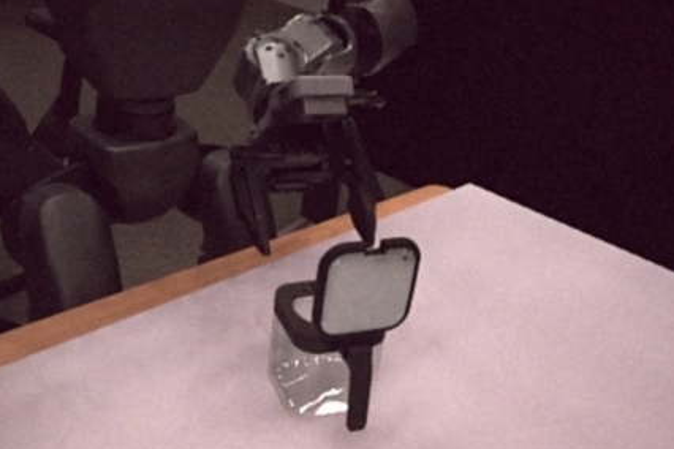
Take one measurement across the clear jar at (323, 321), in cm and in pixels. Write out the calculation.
Real span ~ 8.6 cm
Edge pixels: (273, 311), (384, 335)
Span in pixels = sqrt((384 - 273)**2 + (335 - 311)**2) = 114 px
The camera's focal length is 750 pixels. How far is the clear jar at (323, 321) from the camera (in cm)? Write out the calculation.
Depth = focal length * real span / span in pixels = 750 * 8.6 / 114 = 56.6 cm
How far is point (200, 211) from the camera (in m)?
0.933
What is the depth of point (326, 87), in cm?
54.6
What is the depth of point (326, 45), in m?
0.657
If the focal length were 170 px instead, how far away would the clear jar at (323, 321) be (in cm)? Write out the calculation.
Depth = focal length * real span / span in pixels = 170 * 8.6 / 114 = 12.8 cm
